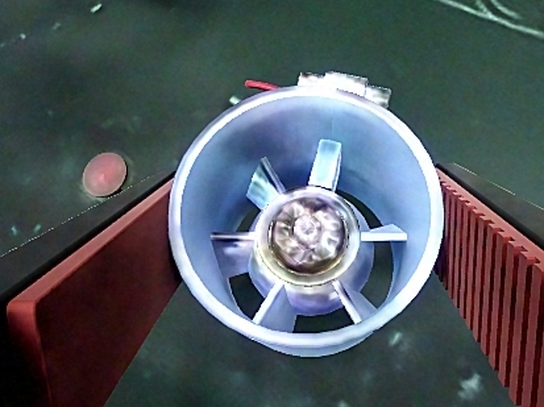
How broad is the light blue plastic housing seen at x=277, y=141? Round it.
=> 6 cm
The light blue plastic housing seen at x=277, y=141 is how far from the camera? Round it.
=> Depth: 13 cm.
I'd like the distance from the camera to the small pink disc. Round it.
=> Estimated at 21 cm.
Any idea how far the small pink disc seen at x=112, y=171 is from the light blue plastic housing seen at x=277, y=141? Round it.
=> Estimated: 11 cm.
